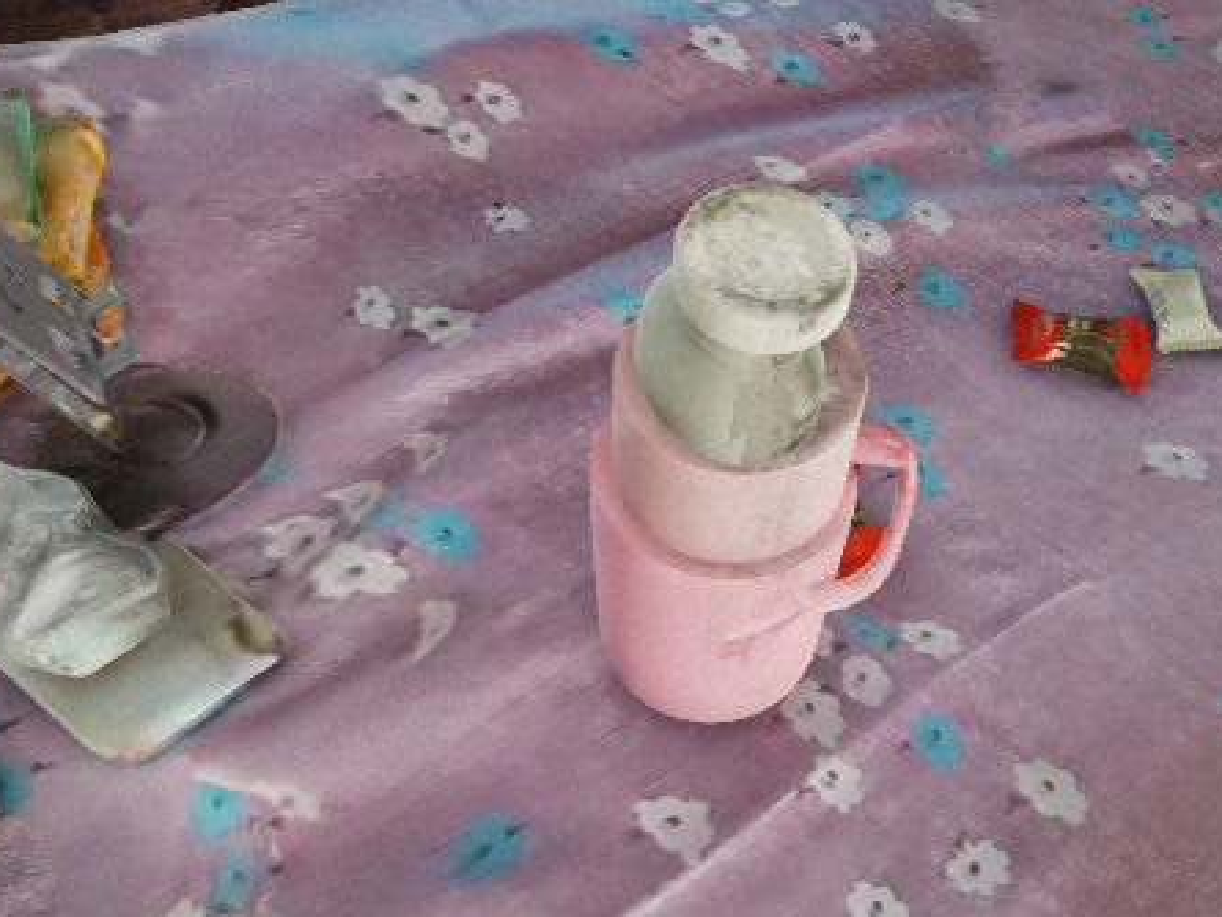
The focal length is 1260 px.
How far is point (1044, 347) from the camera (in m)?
0.547
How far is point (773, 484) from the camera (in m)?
0.326
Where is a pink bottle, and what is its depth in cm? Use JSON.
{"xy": [704, 454], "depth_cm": 32.1}
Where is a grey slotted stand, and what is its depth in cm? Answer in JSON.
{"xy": [174, 470], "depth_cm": 47.2}
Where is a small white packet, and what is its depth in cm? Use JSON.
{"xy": [1162, 292], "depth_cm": 57.2}
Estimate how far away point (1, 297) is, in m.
0.401
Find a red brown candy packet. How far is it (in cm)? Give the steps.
Position in the image: (1094, 350)
Endpoints: (1011, 323), (1147, 358)
Size in the image = √((1147 − 1011)² + (358 − 323)²) = 140 px
Physical size ≈ 6.2 cm
Distance from the camera = focal length × physical size / size in the image = 1260 × 6.2 / 140 = 55.8 cm
